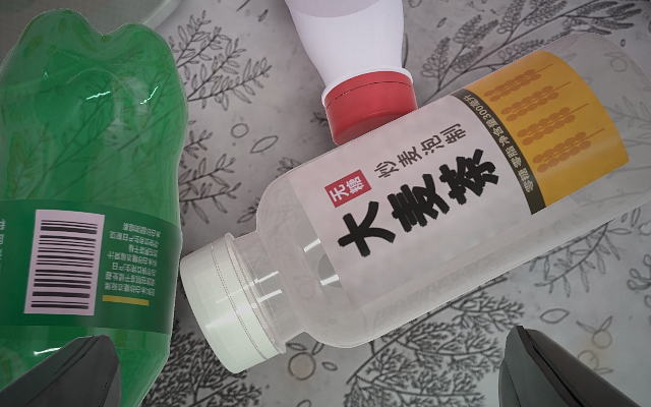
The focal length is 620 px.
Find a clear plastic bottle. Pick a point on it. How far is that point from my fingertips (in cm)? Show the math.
Where the fingertips would meet: at (308, 373), depth ≈ 9.4 cm
Clear plastic bottle: at (383, 251), depth ≈ 16.6 cm
Ahead = object depth − fingertip depth = 16.6 − 9.4 = 7.2 cm
Right of the fingertips ≈ 1.8 cm
Down from the fingertips ≈ -1.3 cm
Straight-line distance = √(ahead² + right² + down²) = √(7.2² + 1.8² + (-1.3)²) = 7.5 cm
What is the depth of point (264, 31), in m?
0.251
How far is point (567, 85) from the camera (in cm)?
17.5
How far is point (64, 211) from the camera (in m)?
0.169
